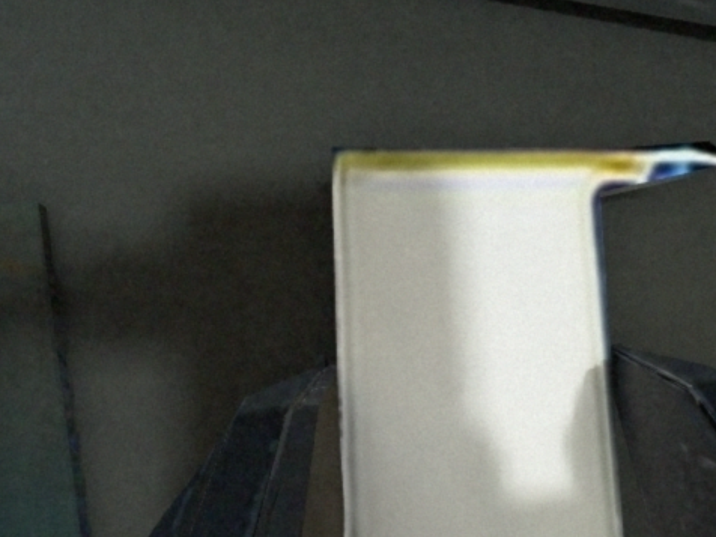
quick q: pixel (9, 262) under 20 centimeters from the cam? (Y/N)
Y.
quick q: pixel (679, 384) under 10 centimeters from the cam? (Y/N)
Y.
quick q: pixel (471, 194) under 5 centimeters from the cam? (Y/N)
N.
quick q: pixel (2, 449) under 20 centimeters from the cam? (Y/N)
Y.
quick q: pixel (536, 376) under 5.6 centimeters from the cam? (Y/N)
N.
